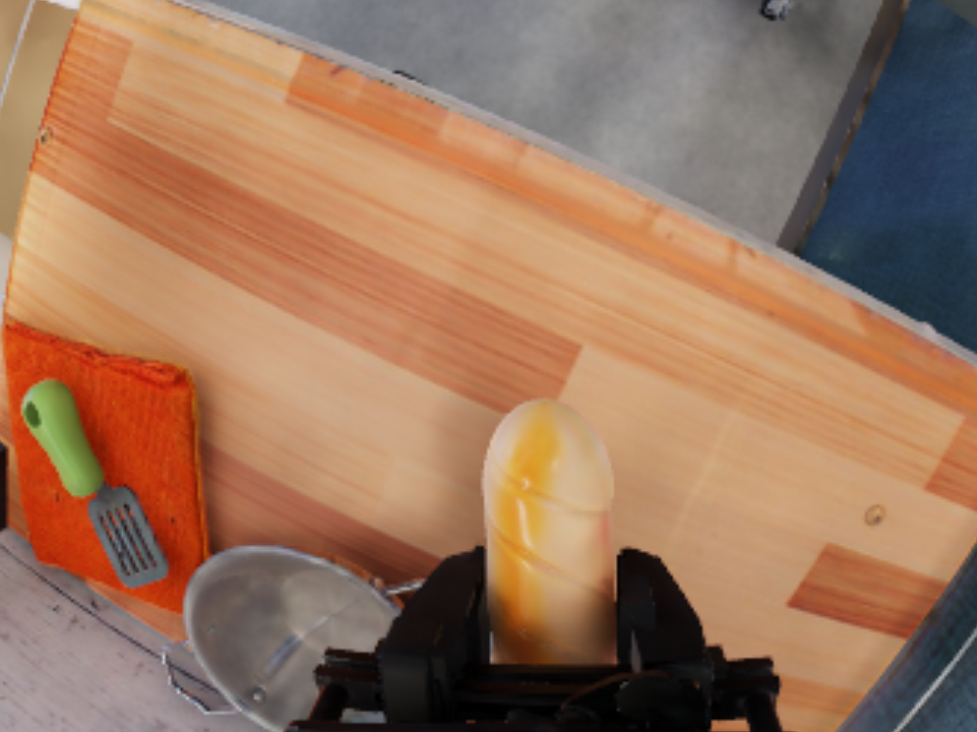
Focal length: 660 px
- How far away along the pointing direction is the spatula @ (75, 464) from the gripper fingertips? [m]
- approximately 0.022m
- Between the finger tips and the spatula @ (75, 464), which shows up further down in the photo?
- the finger tips
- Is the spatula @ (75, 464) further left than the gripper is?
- yes
